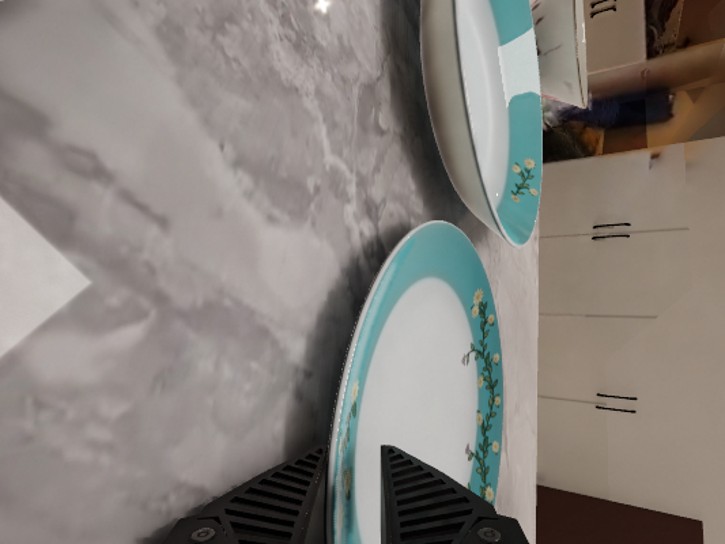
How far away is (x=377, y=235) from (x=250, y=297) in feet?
0.240

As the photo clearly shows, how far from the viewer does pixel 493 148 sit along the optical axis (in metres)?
0.316

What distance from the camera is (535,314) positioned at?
0.470 meters

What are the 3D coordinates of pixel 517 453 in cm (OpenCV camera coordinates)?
(14.2, 16.6, 37.8)

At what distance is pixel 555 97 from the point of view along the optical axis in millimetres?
366

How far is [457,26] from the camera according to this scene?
0.167 meters

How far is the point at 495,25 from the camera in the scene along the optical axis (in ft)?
0.994

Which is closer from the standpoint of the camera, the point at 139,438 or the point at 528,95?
the point at 139,438

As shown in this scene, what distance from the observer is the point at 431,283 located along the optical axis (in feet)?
0.664

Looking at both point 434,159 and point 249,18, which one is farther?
point 434,159

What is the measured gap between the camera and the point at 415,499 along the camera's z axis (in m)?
0.102

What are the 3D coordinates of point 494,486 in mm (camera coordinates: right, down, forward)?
(81, 130, 252)

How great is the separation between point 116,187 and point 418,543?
95 millimetres

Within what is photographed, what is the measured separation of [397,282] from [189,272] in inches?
3.39

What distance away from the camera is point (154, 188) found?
9.4cm

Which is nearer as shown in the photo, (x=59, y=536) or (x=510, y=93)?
(x=59, y=536)

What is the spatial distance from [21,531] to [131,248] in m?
0.052

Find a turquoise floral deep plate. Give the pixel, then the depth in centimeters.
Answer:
(498, 63), 31.7 centimeters
